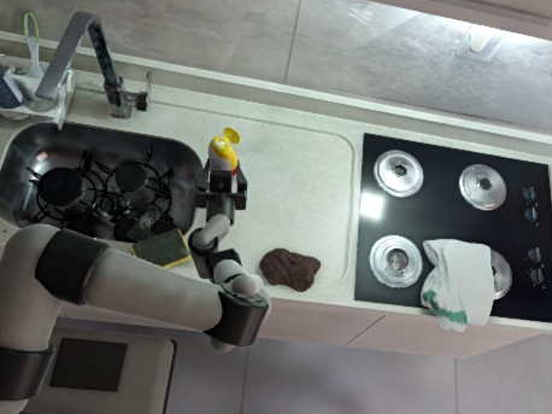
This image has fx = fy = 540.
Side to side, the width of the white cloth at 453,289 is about 0.6 feet.
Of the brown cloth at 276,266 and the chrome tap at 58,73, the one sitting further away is the brown cloth.
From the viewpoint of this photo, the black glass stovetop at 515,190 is 5.0 feet away.
